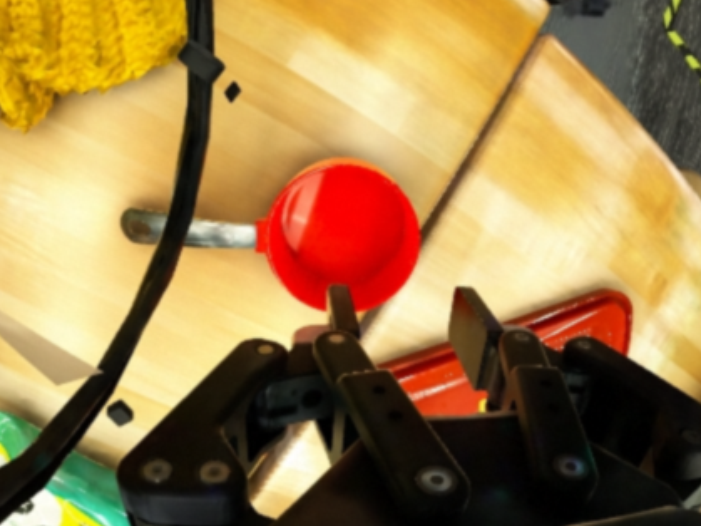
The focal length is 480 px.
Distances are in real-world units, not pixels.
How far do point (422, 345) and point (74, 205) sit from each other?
226mm

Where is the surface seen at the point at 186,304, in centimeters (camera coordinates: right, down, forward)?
(-9.2, 2.3, 25.9)

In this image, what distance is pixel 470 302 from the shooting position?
15.6 cm

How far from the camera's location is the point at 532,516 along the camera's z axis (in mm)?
72

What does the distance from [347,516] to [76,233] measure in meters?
0.22

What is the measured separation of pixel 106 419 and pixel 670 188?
439mm

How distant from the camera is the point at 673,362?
1.292 feet

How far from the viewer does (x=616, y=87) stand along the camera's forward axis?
1.36 m

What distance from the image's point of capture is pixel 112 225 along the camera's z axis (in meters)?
0.23

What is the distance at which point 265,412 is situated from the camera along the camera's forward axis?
117mm

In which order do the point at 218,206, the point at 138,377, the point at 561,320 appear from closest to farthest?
the point at 218,206
the point at 138,377
the point at 561,320

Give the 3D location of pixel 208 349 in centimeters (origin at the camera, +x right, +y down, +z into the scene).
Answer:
(-8.3, 5.1, 27.3)

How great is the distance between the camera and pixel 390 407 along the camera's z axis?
9.1cm

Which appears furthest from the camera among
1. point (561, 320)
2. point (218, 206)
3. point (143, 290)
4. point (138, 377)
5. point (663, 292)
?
point (663, 292)

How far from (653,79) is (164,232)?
1800mm

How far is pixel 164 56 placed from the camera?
0.657 ft

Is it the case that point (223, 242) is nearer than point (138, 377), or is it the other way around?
point (223, 242)

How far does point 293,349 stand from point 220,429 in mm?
43

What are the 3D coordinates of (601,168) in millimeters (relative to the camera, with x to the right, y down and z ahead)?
(171, -63, 294)

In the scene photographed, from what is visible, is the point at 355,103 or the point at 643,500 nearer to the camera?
the point at 643,500

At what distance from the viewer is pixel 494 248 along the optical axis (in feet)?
0.97

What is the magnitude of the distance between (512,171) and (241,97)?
6.43 inches

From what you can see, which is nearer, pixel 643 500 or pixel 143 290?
pixel 643 500
